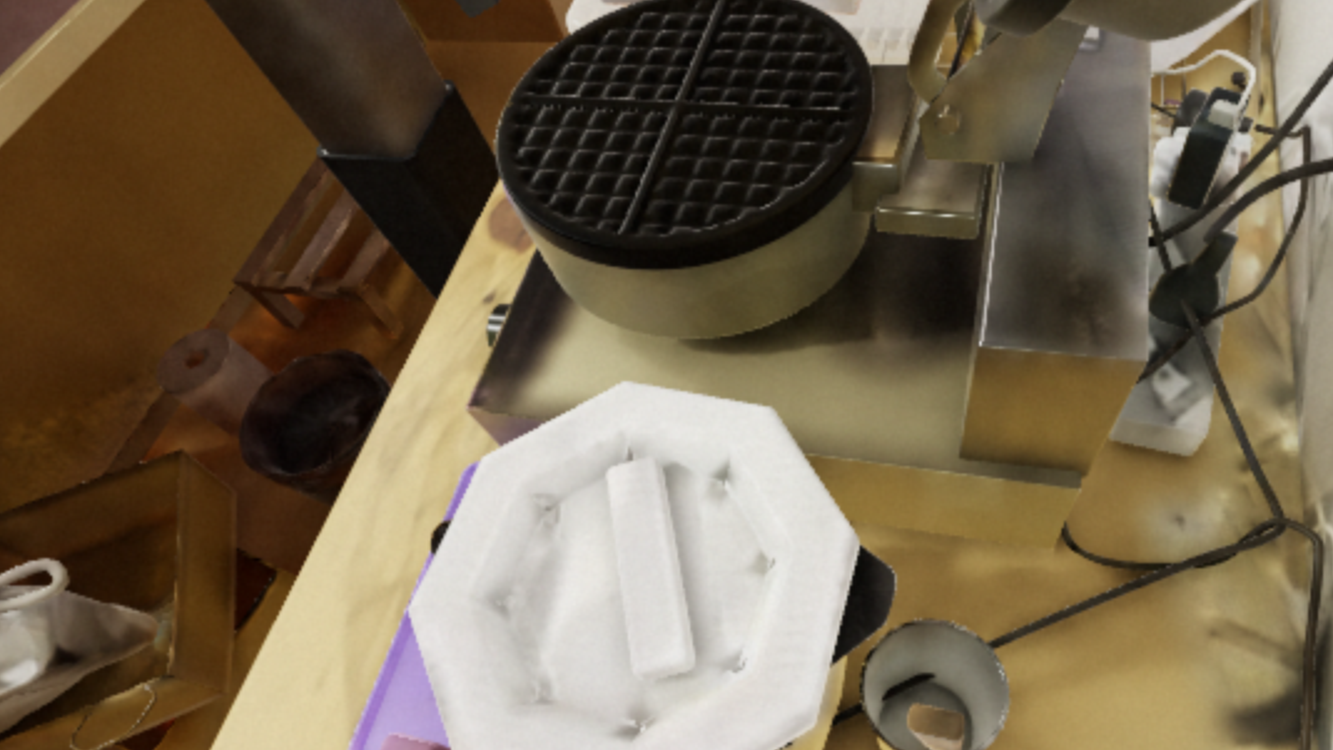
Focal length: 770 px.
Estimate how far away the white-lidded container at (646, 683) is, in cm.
24.6
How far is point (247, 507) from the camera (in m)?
1.747
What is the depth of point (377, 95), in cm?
95.0
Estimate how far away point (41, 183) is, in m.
1.571
